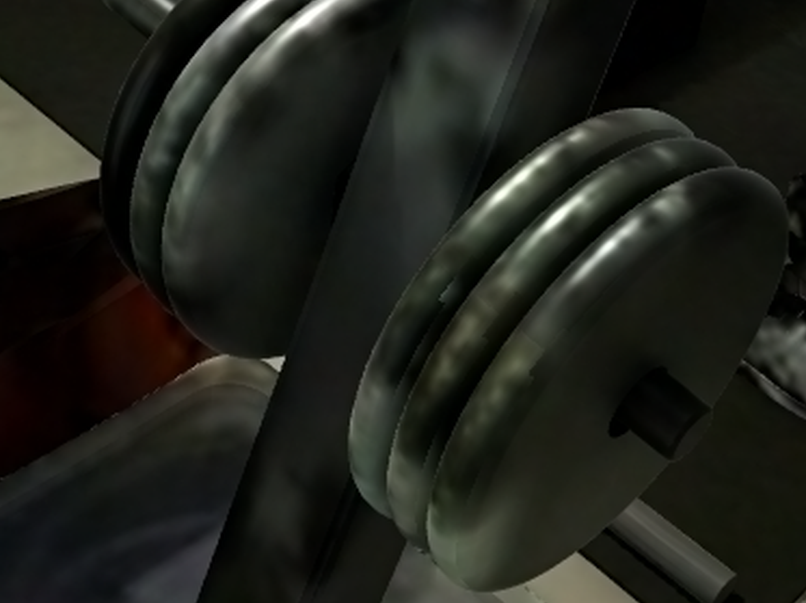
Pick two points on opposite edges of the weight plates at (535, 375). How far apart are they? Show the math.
Physical size ~ 14.7 cm
Endpoints: (395, 524), (735, 164)
Apparent size = sqrt((735 - 395)**2 + (524 - 164)**2) = 495 px
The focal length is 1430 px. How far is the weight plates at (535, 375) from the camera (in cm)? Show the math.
Distance = focal length * physical size / apparent size = 1430 * 14.7 / 495 = 42.5 cm
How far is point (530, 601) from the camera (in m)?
1.05
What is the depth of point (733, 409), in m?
1.59
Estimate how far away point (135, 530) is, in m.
1.06
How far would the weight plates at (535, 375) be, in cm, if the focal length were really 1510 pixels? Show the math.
Distance = focal length * physical size / apparent size = 1510 * 14.7 / 495 = 44.8 cm
